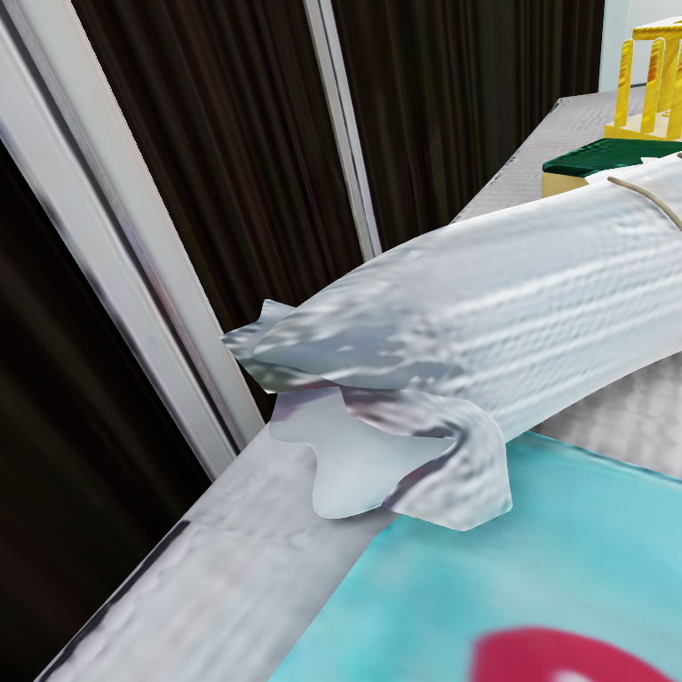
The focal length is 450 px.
What depth would a depth sensor at the camera report for the spot at pixel (0, 604)? Roughly is fine.
Somewhere near 20cm.

What depth would a depth sensor at the camera report for the spot at pixel (572, 111)? Roughly is fine.
Somewhere near 50cm.

What depth would a depth sensor at the camera report for the spot at pixel (15, 536)? Roughly is fine.
Somewhere near 20cm.

